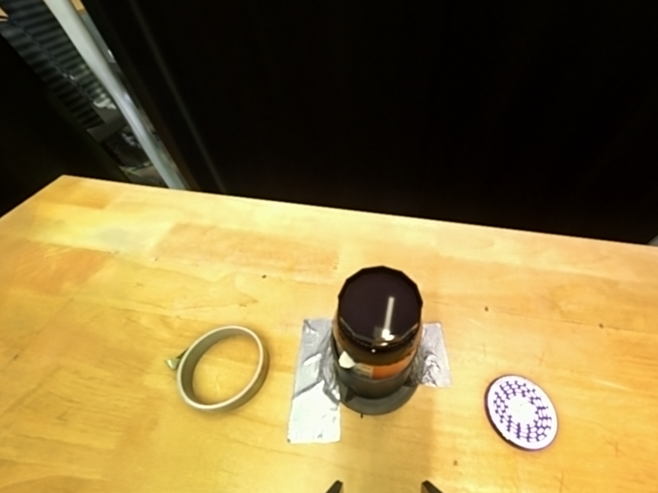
Query: Please find the distance between the dark grey holder at column 360, row 393 and the gripper's fingertips. Answer in a sentence.
Result: The straight-line distance between the gripper tips and the dark grey holder at column 360, row 393 is 16.1 cm.
Query: Which direction along the image's vertical axis must the gripper shift to point at the jar at column 382, row 338? Answer in a sentence.
Result: In the gripper's camera frame, the direction toward the jar at column 382, row 338 is up.
Query: Compute the distance between the fingertips and the tape roll at column 208, row 339. Answer in a sentence.
Result: The Euclidean distance from the gripper fingertips to the tape roll at column 208, row 339 is 26.3 cm.
Query: Is the spot at column 65, row 394 positioned less than 45 cm from the arm's fingertips?
Result: yes
Query: Must the jaws be moved left so they line up with the spot at column 648, row 320?
Result: no
Query: Tell me the along-axis distance from the gripper's tips to the jar at column 382, row 338. Answer in a sentence.
Result: Projected onto the approach axis, the distance from the fingertips to the jar at column 382, row 338 comes to 8.0 cm.
